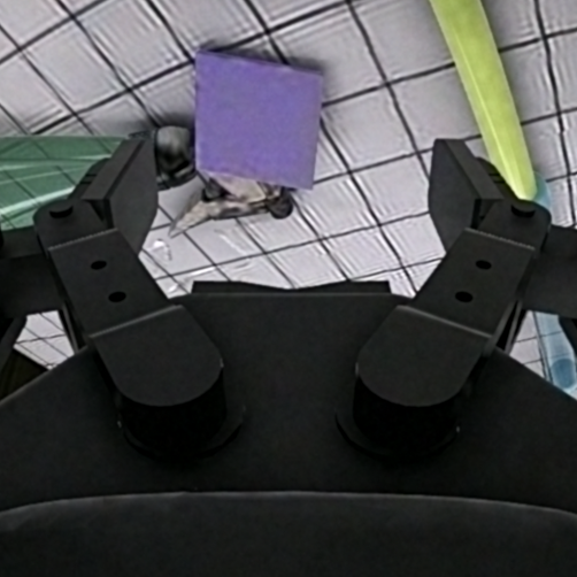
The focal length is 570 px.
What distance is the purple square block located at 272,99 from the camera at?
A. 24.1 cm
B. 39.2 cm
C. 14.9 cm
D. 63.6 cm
A

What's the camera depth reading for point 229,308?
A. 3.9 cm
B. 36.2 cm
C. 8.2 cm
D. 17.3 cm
C

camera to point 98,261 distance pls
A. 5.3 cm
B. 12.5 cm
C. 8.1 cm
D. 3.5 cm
C

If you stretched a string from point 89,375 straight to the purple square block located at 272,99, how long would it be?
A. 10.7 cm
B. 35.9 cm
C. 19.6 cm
C

